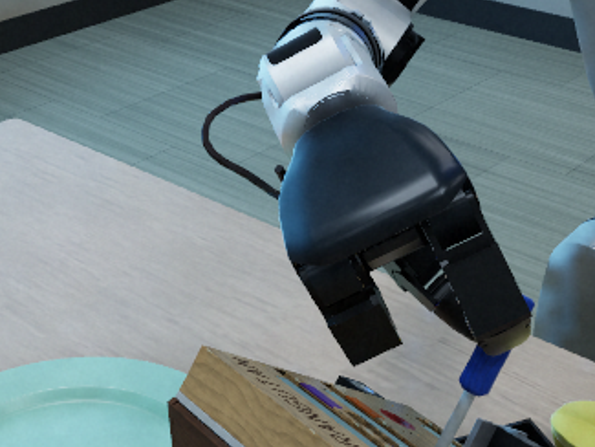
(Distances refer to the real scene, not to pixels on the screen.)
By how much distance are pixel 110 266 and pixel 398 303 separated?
25.1 cm

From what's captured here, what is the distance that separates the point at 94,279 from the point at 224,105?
0.33 m

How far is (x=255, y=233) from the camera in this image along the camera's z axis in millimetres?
964

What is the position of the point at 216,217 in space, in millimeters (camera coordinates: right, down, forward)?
(-75, -6, 993)

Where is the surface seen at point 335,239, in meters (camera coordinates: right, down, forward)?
(0.016, 0.007, 0.454)

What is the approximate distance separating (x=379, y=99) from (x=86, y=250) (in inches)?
19.34

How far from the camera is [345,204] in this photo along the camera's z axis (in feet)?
1.52

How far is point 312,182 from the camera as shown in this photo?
480 mm

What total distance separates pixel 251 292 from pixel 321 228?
42.4cm

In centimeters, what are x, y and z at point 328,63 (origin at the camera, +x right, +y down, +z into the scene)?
(1.5, -7.9, 52.5)

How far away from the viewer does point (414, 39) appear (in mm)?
708

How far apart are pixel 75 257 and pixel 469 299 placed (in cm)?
55.2

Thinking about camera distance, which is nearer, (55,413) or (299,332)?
(55,413)

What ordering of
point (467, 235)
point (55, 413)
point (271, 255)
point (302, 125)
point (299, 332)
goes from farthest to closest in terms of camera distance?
1. point (271, 255)
2. point (299, 332)
3. point (55, 413)
4. point (302, 125)
5. point (467, 235)

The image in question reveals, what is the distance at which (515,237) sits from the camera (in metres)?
2.31

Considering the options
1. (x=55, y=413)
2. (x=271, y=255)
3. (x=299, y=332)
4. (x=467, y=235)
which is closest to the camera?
(x=467, y=235)

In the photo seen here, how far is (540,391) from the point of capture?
0.75 metres

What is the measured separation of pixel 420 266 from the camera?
0.52 meters

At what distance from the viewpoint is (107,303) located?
2.847ft

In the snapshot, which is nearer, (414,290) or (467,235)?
(467,235)

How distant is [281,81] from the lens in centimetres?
52.7

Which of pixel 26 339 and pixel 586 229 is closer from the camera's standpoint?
pixel 26 339

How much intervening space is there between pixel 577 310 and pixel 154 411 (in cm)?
40.0
